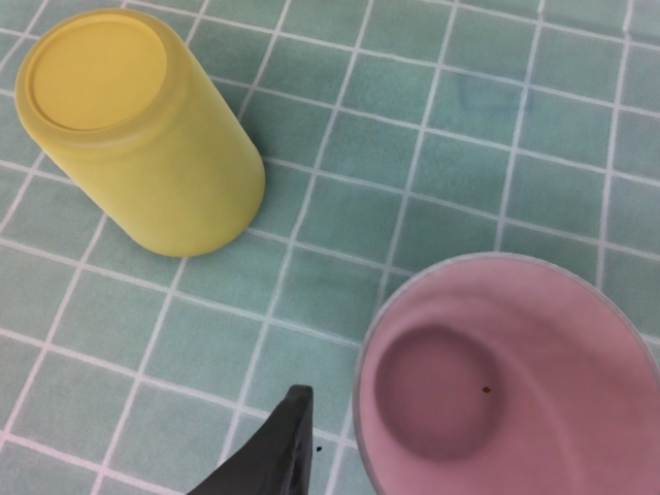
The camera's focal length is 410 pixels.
The distance from the camera to the point at [186, 241] exceeds that to the point at [486, 299] by 4 centimetres.
The distance from the camera to the point at [242, 15] exceeds that to the point at [50, 334] by 5 centimetres.
The distance from the camera to the point at [375, 58] exceeds that to the yellow cup at [92, 81] by 10 centimetres.
Relative to the camera, the point at [499, 172] sits at a depth of 21 centimetres.
Measured in 3D, the distance from the point at [499, 172] to the yellow cup at [92, 81] is 18 centimetres.
Looking through the camera, the point at [611, 67] is about 22 centimetres away.
The distance of the point at [375, 58] from the point at [242, 15] is about 8 centimetres.
The distance separating the point at [50, 334] and the point at [611, 67] is roughly 31 centimetres.
